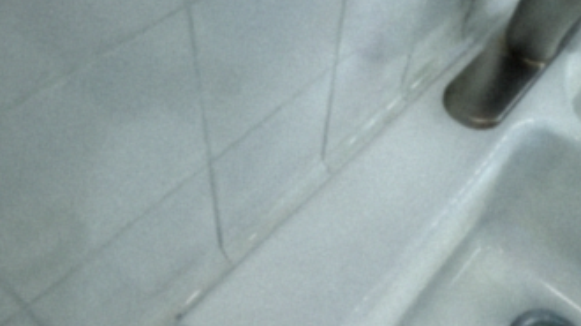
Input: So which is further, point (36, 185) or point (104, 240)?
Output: point (104, 240)
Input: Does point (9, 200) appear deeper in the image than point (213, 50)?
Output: no
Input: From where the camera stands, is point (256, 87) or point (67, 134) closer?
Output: point (67, 134)
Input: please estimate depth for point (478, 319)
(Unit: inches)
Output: 24.2
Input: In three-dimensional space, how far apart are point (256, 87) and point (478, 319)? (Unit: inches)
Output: 16.8
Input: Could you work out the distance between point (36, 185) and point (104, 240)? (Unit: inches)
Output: 2.6
